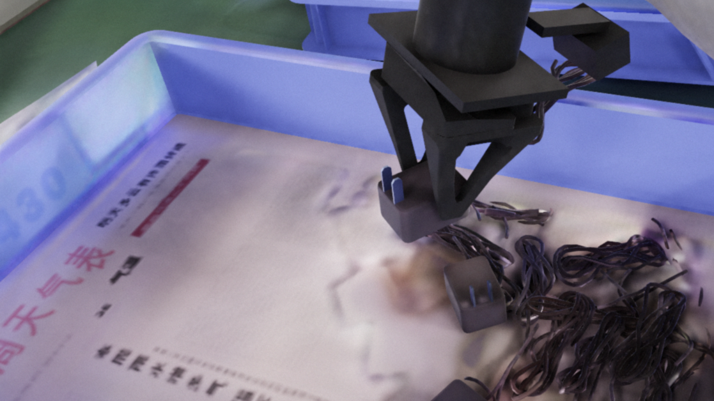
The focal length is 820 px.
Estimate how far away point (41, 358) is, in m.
0.618
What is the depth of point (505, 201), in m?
0.684
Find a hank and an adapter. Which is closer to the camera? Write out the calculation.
Hank: pixel (562, 329), depth ≈ 56.9 cm
Adapter: pixel (397, 204), depth ≈ 47.0 cm
Compare the depths: 47.0 < 56.9
Answer: adapter
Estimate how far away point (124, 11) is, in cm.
106.3
